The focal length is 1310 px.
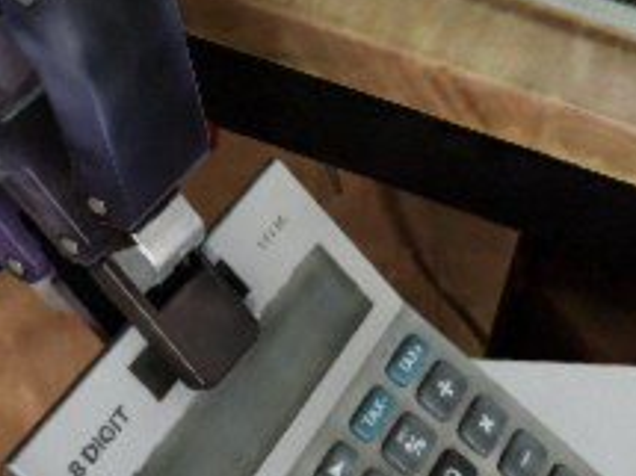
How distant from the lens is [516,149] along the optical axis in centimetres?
60.4

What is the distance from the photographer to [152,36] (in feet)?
0.798

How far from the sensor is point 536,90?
1.860ft

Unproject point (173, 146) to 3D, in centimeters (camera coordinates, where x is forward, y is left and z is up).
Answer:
(25.7, 2.8, 1.8)

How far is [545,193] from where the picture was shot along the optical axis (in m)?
0.615

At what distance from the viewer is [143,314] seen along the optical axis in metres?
0.281

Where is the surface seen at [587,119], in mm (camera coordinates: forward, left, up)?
(564, -118, 52)

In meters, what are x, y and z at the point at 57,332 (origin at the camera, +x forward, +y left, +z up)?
(0.429, 0.082, -0.030)

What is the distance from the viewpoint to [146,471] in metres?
0.279

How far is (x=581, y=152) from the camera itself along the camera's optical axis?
0.577 meters

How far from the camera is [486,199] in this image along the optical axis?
631 millimetres

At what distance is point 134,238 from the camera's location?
26.8 centimetres
